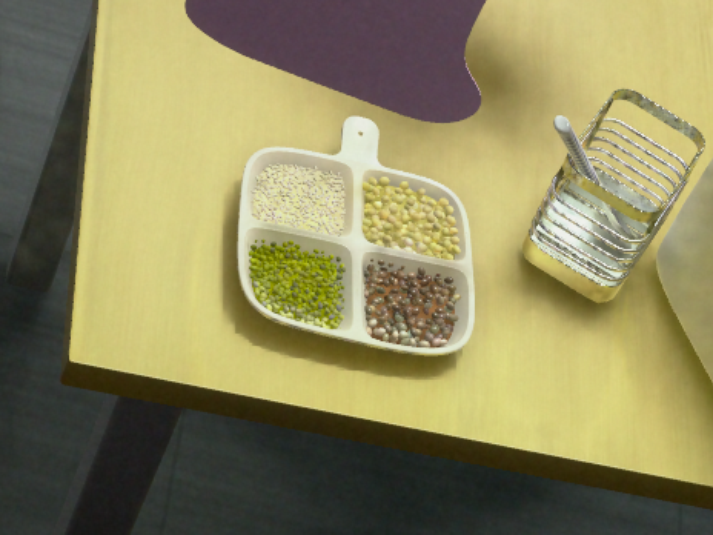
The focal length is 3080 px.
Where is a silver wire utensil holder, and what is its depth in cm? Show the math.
Location: (570, 220)
Endpoints: (559, 280), (664, 109)
Apparent span = sqrt((664 - 559)^2 + (280 - 109)^2) = 201 px
True span: about 13.8 cm
Depth = focal length * true span / apparent span = 3080 * 13.8 / 201 = 211.5 cm
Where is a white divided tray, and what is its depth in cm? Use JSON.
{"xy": [354, 157], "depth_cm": 209.2}
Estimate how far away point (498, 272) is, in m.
2.10
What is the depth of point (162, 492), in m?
2.83
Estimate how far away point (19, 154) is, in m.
3.05
